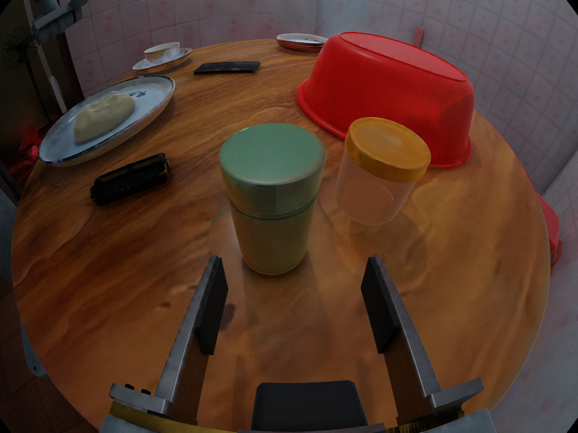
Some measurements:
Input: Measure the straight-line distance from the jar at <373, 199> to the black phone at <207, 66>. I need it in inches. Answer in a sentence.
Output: The segment joining the jar at <373, 199> and the black phone at <207, 66> has a length of 23.2 inches.
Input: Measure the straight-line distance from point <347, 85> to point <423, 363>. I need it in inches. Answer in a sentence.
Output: The segment joining point <347, 85> and point <423, 363> has a length of 14.1 inches.
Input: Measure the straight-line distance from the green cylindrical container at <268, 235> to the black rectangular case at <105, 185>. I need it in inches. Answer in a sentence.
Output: The segment joining the green cylindrical container at <268, 235> and the black rectangular case at <105, 185> has a length of 11.0 inches.
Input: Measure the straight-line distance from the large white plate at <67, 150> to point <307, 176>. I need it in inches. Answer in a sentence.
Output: The segment joining the large white plate at <67, 150> and point <307, 176> has a length of 19.5 inches.
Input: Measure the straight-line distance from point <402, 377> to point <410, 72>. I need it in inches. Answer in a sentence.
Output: The segment joining point <402, 377> and point <410, 72> has a length of 13.7 inches.
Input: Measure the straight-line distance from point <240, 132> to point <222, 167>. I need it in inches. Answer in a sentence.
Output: The segment joining point <240, 132> and point <222, 167> has a length of 1.4 inches.
